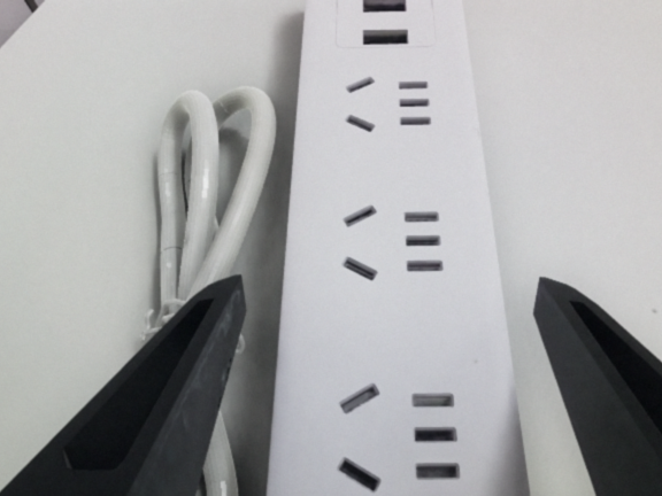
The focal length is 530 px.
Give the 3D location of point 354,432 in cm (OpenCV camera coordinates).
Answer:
(0.5, 3.5, 10.0)

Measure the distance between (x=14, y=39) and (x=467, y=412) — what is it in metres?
0.213

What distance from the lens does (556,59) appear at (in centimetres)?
18.8

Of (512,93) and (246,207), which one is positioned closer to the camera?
(246,207)

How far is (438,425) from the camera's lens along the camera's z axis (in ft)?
0.327

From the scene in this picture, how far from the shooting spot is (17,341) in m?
0.150

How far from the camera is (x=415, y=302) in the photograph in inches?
4.41

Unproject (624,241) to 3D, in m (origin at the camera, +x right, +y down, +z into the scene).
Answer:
(0.086, -0.002, 0.150)

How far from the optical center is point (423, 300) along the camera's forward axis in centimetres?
11.2

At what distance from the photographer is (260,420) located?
135 mm

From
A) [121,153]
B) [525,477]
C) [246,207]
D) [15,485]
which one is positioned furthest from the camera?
[121,153]

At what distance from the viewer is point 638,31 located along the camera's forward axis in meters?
0.192

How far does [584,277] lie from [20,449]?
6.03 inches

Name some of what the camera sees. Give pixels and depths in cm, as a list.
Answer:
- white electrical accessory (192,265): 13.3 cm

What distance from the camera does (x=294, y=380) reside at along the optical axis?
10.6cm

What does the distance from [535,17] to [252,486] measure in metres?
0.188

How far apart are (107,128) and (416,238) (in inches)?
4.77

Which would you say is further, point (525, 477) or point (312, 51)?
point (312, 51)
